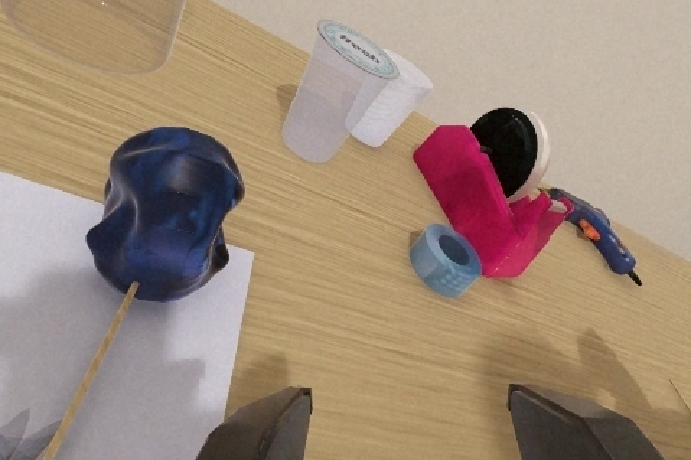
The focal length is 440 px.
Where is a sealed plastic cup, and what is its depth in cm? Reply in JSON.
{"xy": [344, 88], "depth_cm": 32.3}
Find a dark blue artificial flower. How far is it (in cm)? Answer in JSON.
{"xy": [162, 178], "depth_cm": 18.3}
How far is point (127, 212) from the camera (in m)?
0.190
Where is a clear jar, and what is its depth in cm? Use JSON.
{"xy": [94, 2], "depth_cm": 27.0}
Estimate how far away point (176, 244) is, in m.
0.183
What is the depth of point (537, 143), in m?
0.401
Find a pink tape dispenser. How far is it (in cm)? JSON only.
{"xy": [496, 250], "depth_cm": 38.9}
